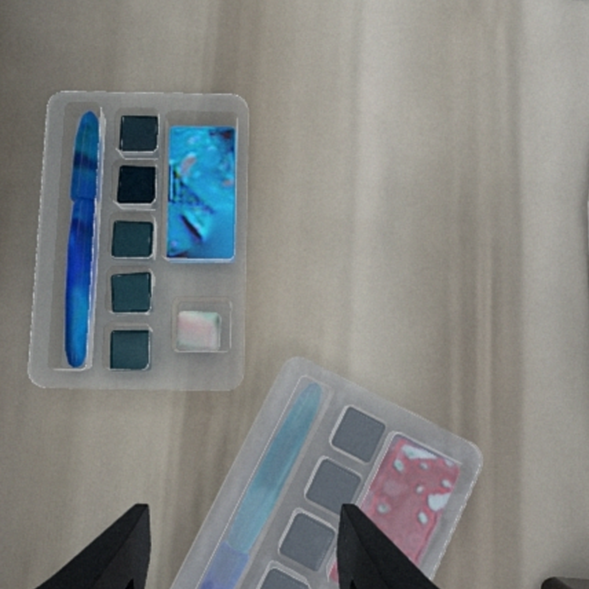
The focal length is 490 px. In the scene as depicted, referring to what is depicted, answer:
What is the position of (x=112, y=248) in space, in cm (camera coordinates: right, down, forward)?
(-9.2, -2.3, 23.8)

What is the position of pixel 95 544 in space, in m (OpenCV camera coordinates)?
(-0.035, 0.043, 0.080)

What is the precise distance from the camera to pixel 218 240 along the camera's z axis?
24.6 centimetres

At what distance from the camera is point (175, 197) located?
9.75 inches

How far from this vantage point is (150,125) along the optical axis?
250 millimetres

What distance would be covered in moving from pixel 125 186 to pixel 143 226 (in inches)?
0.90

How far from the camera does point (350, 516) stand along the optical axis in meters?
0.095

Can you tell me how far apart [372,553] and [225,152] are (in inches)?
8.46

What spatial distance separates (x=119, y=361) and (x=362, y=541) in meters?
0.175

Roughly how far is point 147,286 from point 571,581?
0.799 ft

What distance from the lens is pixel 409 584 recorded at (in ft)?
0.233

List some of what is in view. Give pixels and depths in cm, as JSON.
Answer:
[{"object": "pastel square candy", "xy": [190, 336], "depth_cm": 23.5}, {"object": "blue pen", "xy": [79, 317], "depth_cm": 22.8}, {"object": "blue patterned rectangle", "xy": [211, 183], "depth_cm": 25.1}, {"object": "dark teal square block", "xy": [127, 293], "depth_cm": 23.5}]

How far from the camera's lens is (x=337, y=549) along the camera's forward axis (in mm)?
105

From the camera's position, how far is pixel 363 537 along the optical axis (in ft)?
0.282

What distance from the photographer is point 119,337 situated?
0.231 metres
